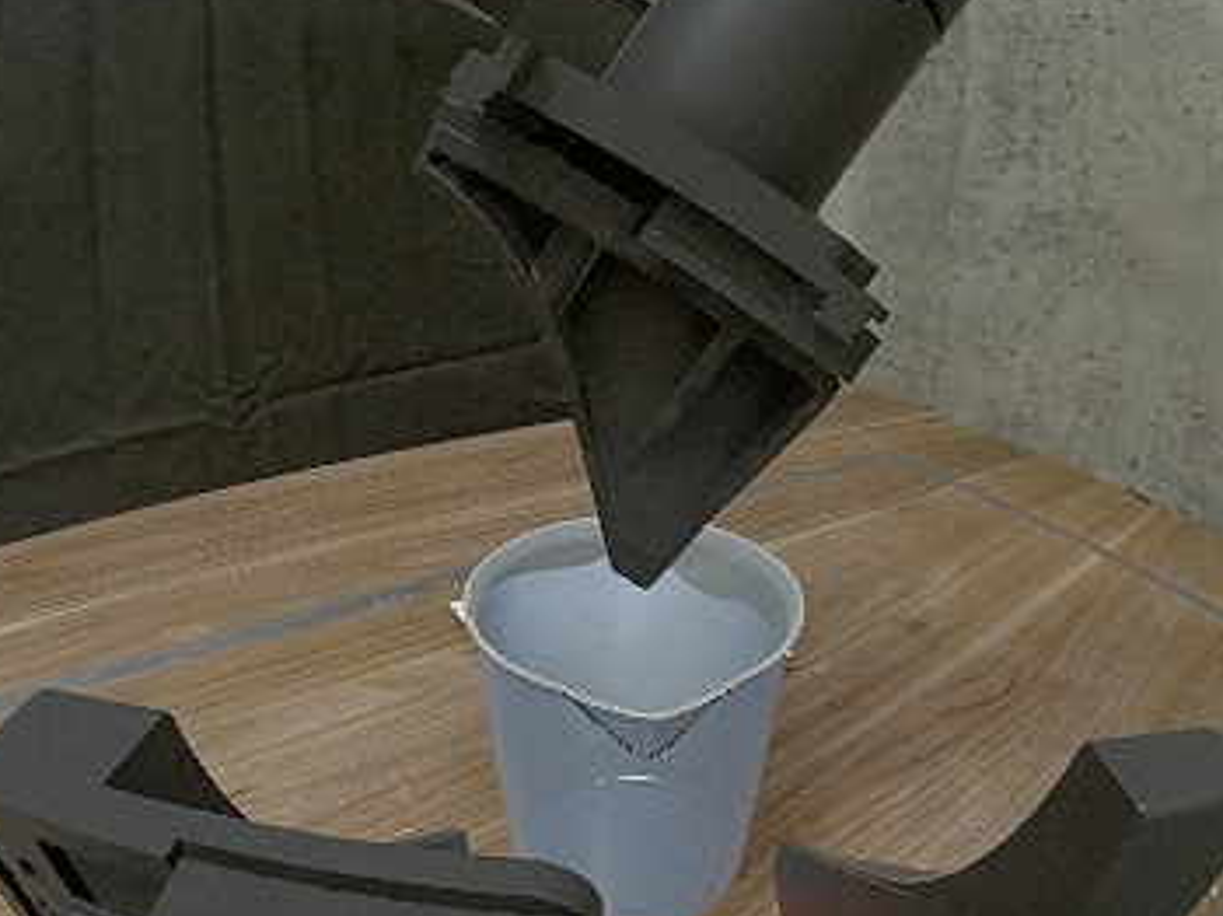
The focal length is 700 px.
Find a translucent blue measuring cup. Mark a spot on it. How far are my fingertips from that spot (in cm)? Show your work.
Where the fingertips would meet: at (622, 853), depth ≈ 15.2 cm
Translucent blue measuring cup: at (578, 739), depth ≈ 13.2 cm
Ahead = object depth - fingertip depth = 13.2 - 15.2 = -2.0 cm
Right of the fingertips ≈ -0.9 cm
Down from the fingertips ≈ -3.4 cm
Total distance = √(ahead² + right² + down²) = √((-2.0)² + (-0.9)² + (-3.4)²) = 4.0 cm
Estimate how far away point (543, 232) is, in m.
0.145
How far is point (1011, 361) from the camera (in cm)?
78.2
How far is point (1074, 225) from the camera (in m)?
0.652
